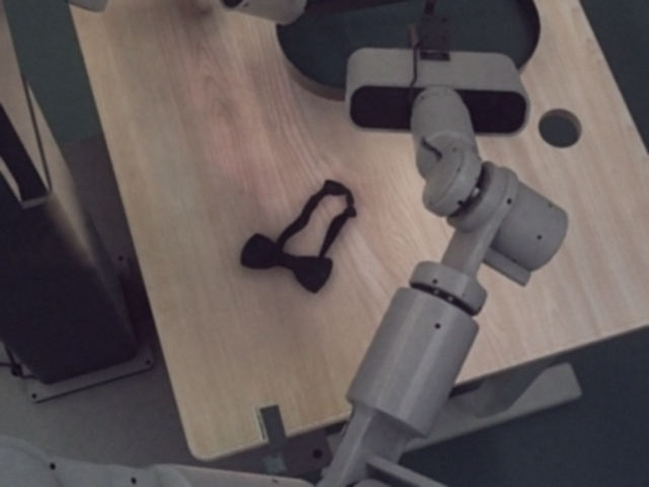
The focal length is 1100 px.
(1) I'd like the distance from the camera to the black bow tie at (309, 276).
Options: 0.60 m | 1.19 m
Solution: 1.19 m
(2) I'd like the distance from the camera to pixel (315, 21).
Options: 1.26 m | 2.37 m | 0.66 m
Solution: 1.26 m
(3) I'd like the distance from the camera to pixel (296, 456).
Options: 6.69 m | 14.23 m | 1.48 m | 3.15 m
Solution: 1.48 m
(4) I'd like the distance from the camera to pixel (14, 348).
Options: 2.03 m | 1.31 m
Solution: 1.31 m
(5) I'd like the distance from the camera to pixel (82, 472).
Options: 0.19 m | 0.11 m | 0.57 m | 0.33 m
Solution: 0.57 m
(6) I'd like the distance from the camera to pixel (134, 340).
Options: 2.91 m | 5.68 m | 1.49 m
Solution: 1.49 m
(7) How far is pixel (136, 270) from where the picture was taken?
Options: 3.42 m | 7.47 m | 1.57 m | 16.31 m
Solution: 1.57 m
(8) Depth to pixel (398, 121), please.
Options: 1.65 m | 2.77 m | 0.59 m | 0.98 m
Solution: 0.98 m
